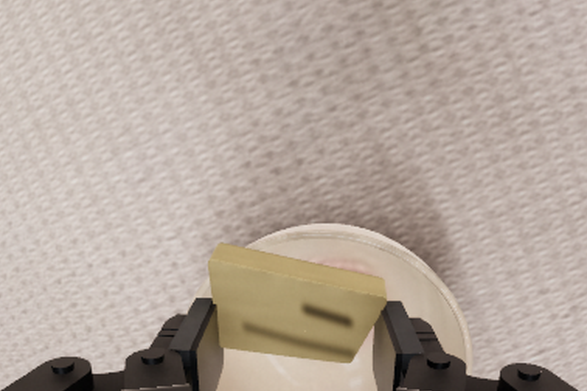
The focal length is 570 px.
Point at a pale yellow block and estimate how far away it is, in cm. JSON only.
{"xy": [314, 304], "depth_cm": 14.7}
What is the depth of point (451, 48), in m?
0.223
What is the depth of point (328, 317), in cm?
14.8
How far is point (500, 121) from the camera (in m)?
0.232
